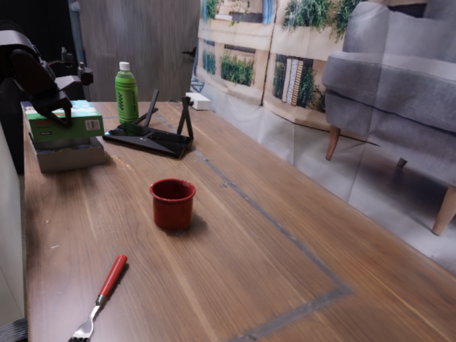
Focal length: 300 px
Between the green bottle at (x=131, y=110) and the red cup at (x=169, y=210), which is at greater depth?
The green bottle
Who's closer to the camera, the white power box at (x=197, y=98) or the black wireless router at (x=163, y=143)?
The black wireless router
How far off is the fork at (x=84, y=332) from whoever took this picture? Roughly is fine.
0.41 m
